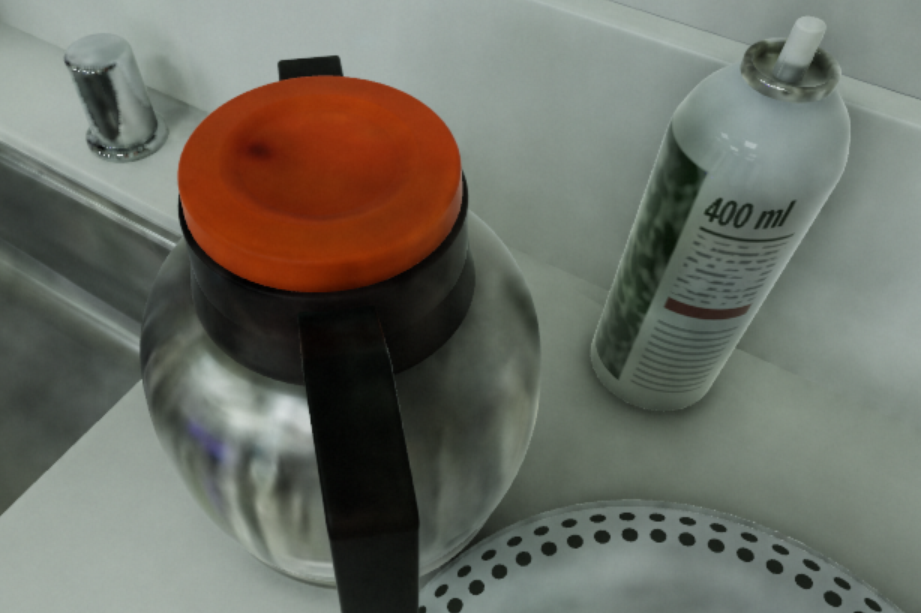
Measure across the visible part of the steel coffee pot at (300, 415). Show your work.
Actual span ≈ 13.6 cm
Edges: (169, 463), (532, 432)
Apparent span = sqrt((532 - 169)^2 + (463 - 432)^2) = 364 px
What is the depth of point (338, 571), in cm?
19.1
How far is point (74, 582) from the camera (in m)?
0.340
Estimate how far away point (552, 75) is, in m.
0.355
